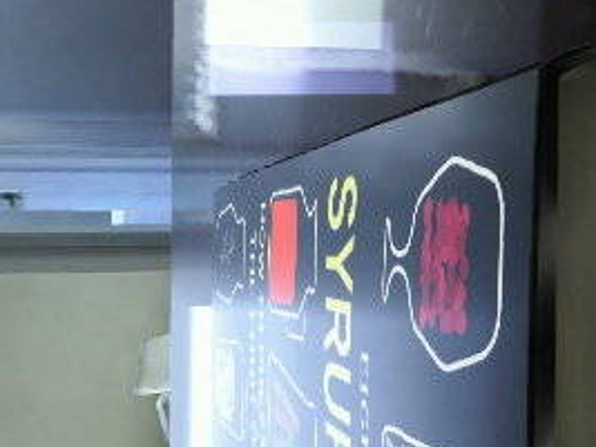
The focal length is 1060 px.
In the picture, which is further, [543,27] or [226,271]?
[226,271]

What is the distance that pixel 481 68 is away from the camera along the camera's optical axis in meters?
0.192

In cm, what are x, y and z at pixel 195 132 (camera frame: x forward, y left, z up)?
(52.6, 5.1, 4.5)

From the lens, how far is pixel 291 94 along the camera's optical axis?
1.088 ft

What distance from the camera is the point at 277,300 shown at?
0.230 m

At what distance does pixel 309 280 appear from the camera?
0.664 ft

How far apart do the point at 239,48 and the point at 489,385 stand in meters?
0.311

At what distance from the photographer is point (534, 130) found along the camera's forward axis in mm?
109

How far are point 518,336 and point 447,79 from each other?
0.105 meters

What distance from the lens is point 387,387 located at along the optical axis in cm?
15.2

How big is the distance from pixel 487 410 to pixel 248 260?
0.495ft

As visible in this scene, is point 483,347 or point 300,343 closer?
point 483,347

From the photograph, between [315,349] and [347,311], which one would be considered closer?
[347,311]

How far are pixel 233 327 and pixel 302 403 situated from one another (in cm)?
7.7

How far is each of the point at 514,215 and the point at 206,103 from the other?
389mm

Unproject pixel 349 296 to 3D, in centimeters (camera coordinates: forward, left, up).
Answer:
(17.4, -0.8, -1.2)

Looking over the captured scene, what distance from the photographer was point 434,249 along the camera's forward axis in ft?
0.441

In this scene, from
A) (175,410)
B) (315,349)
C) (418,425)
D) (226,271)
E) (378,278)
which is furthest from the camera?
(175,410)

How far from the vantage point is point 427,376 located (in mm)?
135

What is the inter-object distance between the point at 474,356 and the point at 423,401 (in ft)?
0.060

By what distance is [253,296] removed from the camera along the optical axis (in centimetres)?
25.7

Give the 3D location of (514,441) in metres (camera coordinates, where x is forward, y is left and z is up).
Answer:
(0.110, -0.023, -0.023)

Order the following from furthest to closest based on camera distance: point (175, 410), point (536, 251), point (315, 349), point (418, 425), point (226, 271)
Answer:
point (175, 410) → point (226, 271) → point (315, 349) → point (418, 425) → point (536, 251)
